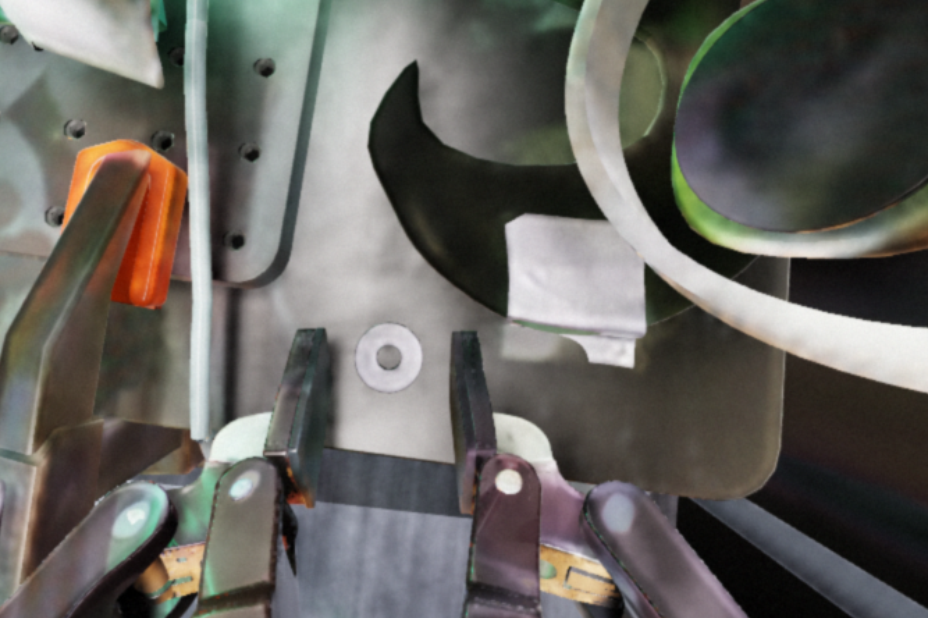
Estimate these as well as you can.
What would you say the width of the washer located at (411, 359) is?

About 2.0 cm.

From this vantage point, how far off is the curved band located at (845, 66)?

About 8.1 cm.

